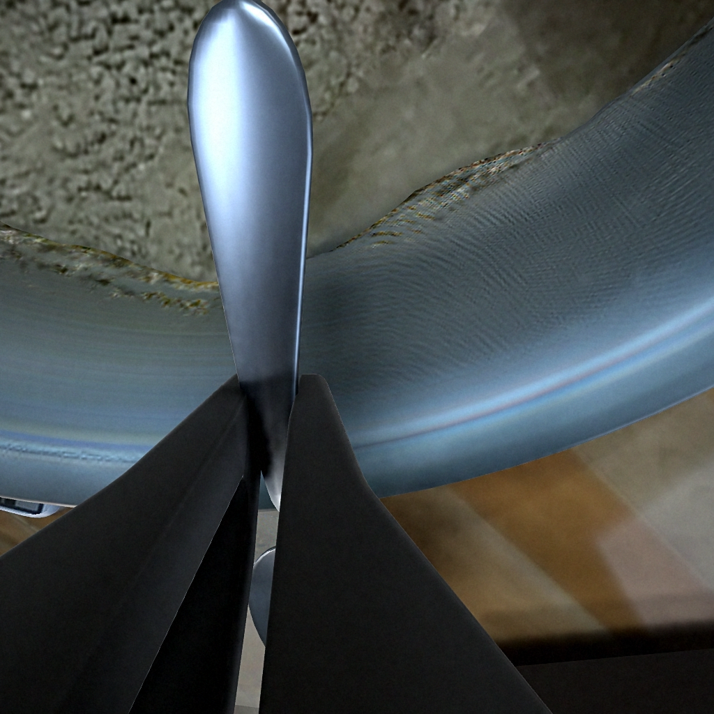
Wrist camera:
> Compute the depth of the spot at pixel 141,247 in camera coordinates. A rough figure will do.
Depth: 0.22 m.
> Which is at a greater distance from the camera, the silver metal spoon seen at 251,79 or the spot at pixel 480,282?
The spot at pixel 480,282 is deeper.
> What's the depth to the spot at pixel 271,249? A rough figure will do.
The depth is 0.07 m.
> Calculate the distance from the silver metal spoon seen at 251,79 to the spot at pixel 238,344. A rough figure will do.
0.03 m or so.
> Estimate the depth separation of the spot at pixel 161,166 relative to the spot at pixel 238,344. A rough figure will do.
Roughly 0.13 m.
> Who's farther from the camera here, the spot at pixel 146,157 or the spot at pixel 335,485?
My answer is the spot at pixel 146,157.
